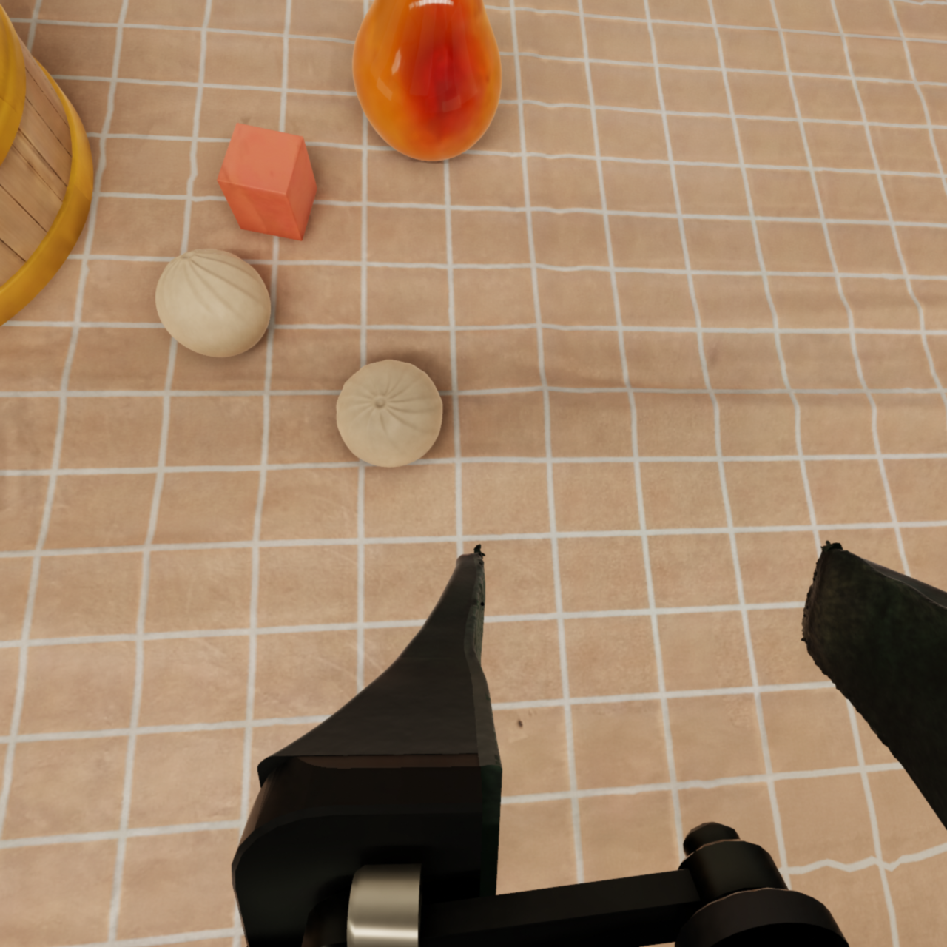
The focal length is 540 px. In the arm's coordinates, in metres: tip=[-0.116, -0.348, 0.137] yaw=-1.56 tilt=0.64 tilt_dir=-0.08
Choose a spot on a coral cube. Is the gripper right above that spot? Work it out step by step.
Coral cube: at (273, 163)
Going straight down, the gripper lands at: (524, 599)
Offset right in the image ≈ -0.126 m
Offset up in the image ≈ 0.212 m
Image right, in the arm's axes = (cos(yaw), sin(yaw)) = (cos(-1.56), sin(-1.56)) = (0.011, -1.000)
Image up, in the arm's axes = (-sin(yaw), cos(yaw)) = (1.000, 0.011)
Move = offset right × image right + offset up × image up = -0.126 × (0.011, -1.000) + 0.212 × (1.000, 0.011) = (0.211, 0.128) m
Target = tip + move = (-0.116, -0.348) + (0.211, 0.128) = (0.095, -0.220) m
Length of the move = √(0.211² + 0.128²) = 0.247 m
Lined up (within 0.02 m)? 0.247 ≥ 0.02, so no
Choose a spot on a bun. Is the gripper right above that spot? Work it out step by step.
Bun: at (387, 424)
Going straight down, the gripper lands at: (524, 599)
Offset right in the image ≈ -0.066 m
Offset up in the image ≈ 0.077 m
Image right, in the arm's axes = (cos(yaw), sin(yaw)) = (cos(-1.56), sin(-1.56)) = (0.011, -1.000)
Image up, in the arm's axes = (-sin(yaw), cos(yaw)) = (1.000, 0.011)
Move = offset right × image right + offset up × image up = -0.066 × (0.011, -1.000) + 0.077 × (1.000, 0.011) = (0.076, 0.067) m
Target = tip + move = (-0.116, -0.348) + (0.076, 0.067) = (-0.040, -0.281) m
Length of the move = √(0.076² + 0.067²) = 0.101 m
Lined up (within 0.02 m)? 0.101 ≥ 0.02, so no
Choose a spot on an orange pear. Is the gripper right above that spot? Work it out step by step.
Orange pear: at (416, 50)
Going straight down, the gripper lands at: (524, 599)
Offset right in the image ≈ -0.055 m
Offset up in the image ≈ 0.255 m
Image right, in the arm's axes = (cos(yaw), sin(yaw)) = (cos(-1.56), sin(-1.56)) = (0.011, -1.000)
Image up, in the arm's axes = (-sin(yaw), cos(yaw)) = (1.000, 0.011)
Move = offset right × image right + offset up × image up = -0.055 × (0.011, -1.000) + 0.255 × (1.000, 0.011) = (0.254, 0.058) m
Target = tip + move = (-0.116, -0.348) + (0.254, 0.058) = (0.138, -0.290) m
Length of the move = √(0.254² + 0.058²) = 0.261 m
Lined up (within 0.02 m)? 0.261 ≥ 0.02, so no
